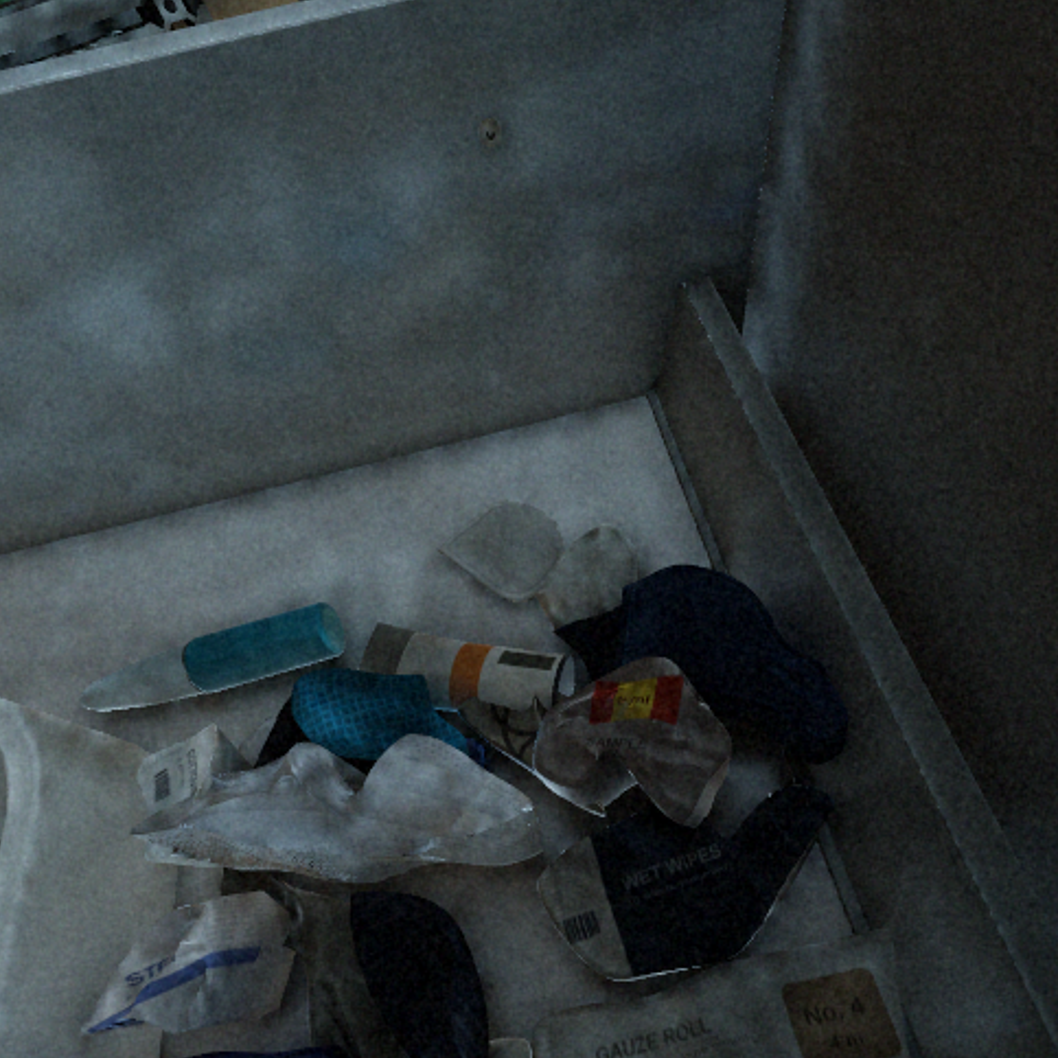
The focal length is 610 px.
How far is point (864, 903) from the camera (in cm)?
22.1
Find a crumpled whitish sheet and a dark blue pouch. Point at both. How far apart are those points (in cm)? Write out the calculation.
Crumpled whitish sheet: at (353, 840), depth ≈ 18.0 cm
Dark blue pouch: at (813, 723), depth ≈ 21.6 cm
Gap in the image plane ≈ 15.0 cm
Depth gap = 21.6 - 18.0 = 3.6 cm
Straight-line distance = √(gap in the image plane² + depth gap²) = √(15.0² + 3.6²) = 15.4 cm
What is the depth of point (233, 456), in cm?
32.8
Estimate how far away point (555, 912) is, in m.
0.204
